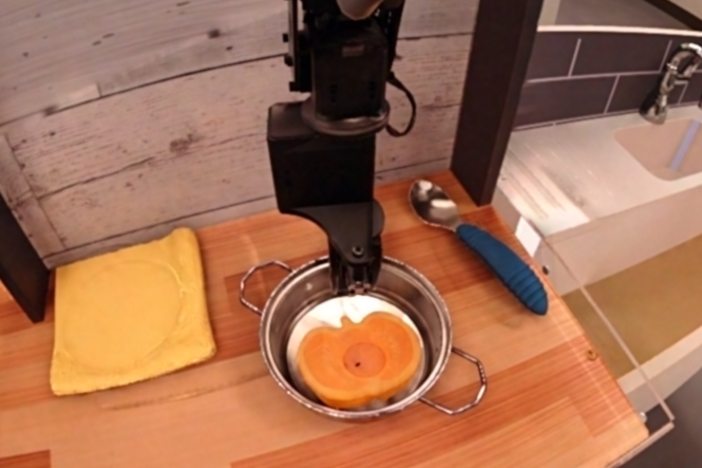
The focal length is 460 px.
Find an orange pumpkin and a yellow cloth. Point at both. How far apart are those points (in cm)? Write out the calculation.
Orange pumpkin: at (392, 358), depth ≈ 22.0 cm
Yellow cloth: at (143, 320), depth ≈ 25.5 cm
Difference in the image plane ≈ 15.0 cm
Depth difference = 25.5 - 22.0 = 3.5 cm
Total distance = √(difference in the image plane² + depth difference²) = √(15.0² + 3.5²) = 15.4 cm
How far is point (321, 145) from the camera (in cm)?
19.3
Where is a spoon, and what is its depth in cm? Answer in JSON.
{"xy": [503, 265], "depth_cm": 28.4}
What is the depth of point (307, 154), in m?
0.196
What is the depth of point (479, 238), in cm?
30.1
